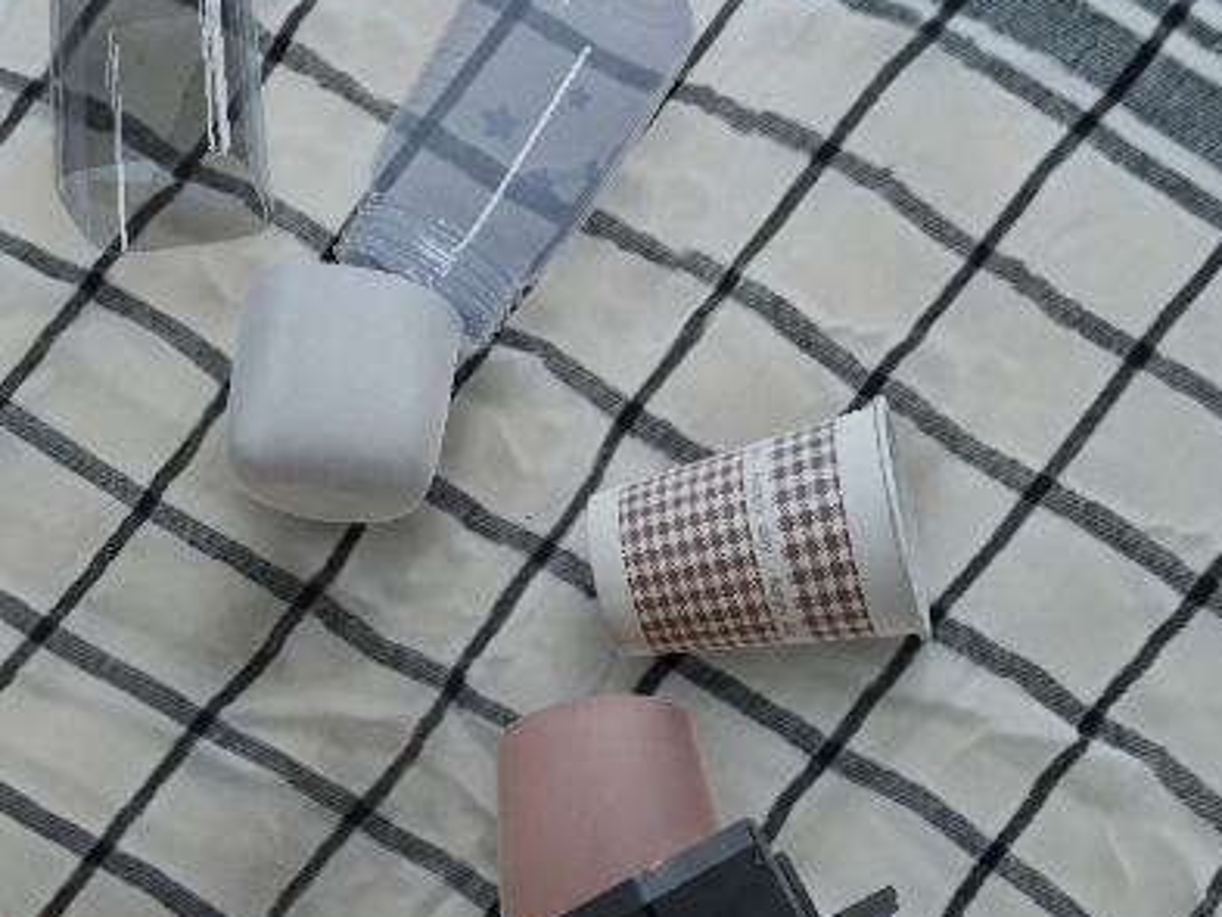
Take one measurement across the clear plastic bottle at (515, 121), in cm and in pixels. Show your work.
Actual size: about 6.7 cm
Edges: (423, 64), (609, 180)
Size in the image = sqrt((609 - 423)^2 + (180 - 64)^2) = 219 px
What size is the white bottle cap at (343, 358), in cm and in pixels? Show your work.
Actual size: about 8.0 cm
Edges: (317, 518), (359, 267)
Size in the image = sqrt((359 - 317)^2 + (518 - 267)^2) = 254 px
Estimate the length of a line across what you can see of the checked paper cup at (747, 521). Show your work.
Actual size: about 5.9 cm
Edges: (733, 449), (773, 646)
Size in the image = sqrt((773 - 733)^2 + (646 - 449)^2) = 201 px
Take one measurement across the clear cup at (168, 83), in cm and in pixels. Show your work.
Actual size: about 6.9 cm
Edges: (49, 95), (261, 75)
Size in the image = sqrt((261 - 49)^2 + (95 - 75)^2) = 213 px
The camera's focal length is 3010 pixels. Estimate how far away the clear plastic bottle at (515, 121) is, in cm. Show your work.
Depth = focal length * actual size / size in the image = 3010 * 6.7 / 219 = 92.1 cm
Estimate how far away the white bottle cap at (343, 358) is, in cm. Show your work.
Depth = focal length * actual size / size in the image = 3010 * 8.0 / 254 = 94.8 cm
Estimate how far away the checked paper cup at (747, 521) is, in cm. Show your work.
Depth = focal length * actual size / size in the image = 3010 * 5.9 / 201 = 88.4 cm
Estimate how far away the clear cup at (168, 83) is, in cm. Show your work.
Depth = focal length * actual size / size in the image = 3010 * 6.9 / 213 = 97.5 cm
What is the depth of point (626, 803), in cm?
84.4
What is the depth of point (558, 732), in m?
0.856
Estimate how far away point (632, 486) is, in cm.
89.2
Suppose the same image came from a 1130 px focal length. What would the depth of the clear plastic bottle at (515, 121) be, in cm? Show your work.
Depth = focal length * actual size / size in the image = 1130 * 6.7 / 219 = 34.6 cm
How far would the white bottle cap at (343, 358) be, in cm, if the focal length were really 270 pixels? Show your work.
Depth = focal length * actual size / size in the image = 270 * 8.0 / 254 = 8.5 cm
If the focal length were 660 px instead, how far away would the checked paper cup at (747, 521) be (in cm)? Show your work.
Depth = focal length * actual size / size in the image = 660 * 5.9 / 201 = 19.4 cm
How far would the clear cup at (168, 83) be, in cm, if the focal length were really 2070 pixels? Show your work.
Depth = focal length * actual size / size in the image = 2070 * 6.9 / 213 = 67.1 cm
